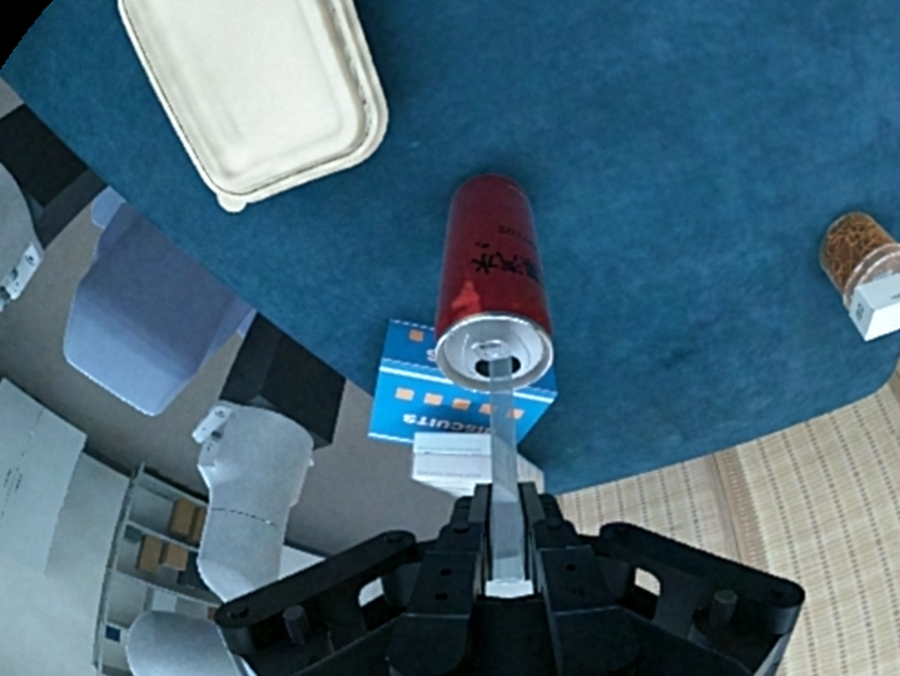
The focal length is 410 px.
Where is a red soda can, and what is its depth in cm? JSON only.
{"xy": [483, 221], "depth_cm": 20.7}
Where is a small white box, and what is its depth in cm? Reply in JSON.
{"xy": [891, 314], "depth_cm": 22.0}
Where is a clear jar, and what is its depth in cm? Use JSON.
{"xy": [868, 235], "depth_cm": 22.8}
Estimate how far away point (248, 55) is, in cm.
13.1
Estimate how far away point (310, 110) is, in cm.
16.5
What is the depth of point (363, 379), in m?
0.43
